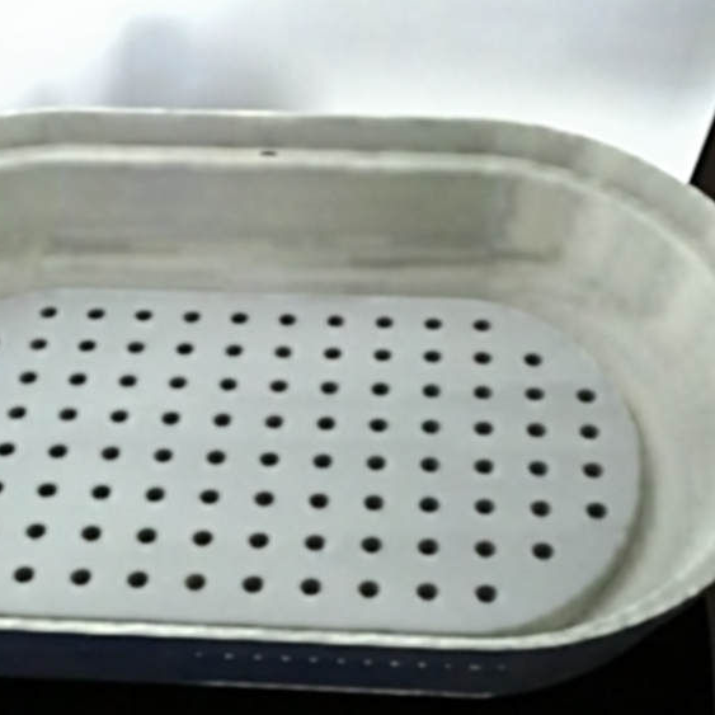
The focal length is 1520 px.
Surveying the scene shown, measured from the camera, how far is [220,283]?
20.15 inches

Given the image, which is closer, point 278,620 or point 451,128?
point 278,620

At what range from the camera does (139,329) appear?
19.22 inches

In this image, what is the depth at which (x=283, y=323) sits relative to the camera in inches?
19.52

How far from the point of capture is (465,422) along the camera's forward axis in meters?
0.456

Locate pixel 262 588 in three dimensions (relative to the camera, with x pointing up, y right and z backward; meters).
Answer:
(-0.063, -0.026, -0.413)

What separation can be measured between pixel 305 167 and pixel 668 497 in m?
0.160

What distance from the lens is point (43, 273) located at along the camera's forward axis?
0.514 m

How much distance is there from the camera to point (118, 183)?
0.505m

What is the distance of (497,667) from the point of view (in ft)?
1.139

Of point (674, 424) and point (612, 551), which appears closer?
point (612, 551)

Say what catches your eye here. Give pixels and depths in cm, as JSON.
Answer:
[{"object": "white tray", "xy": [263, 352], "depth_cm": 48.0}]

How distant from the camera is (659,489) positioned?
442 millimetres

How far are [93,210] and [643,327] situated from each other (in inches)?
7.31

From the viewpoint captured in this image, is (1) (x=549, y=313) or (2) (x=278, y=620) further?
(1) (x=549, y=313)

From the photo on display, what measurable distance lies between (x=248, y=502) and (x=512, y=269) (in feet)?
0.435

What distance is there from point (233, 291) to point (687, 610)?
18.7 centimetres

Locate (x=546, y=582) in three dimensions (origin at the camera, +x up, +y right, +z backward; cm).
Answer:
(-6.0, 5.1, -41.0)
